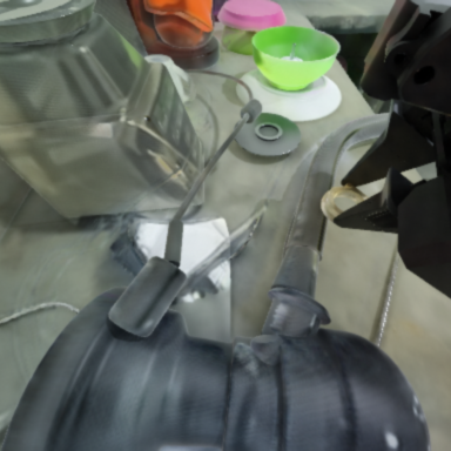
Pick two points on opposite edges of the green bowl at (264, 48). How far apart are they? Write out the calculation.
Real span ≈ 14.1 cm
Edge pixels: (253, 58), (335, 58)
Span in the image = 335 − 253 = 82 px
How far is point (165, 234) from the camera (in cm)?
23.3
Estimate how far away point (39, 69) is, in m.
0.146
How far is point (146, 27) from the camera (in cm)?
44.6
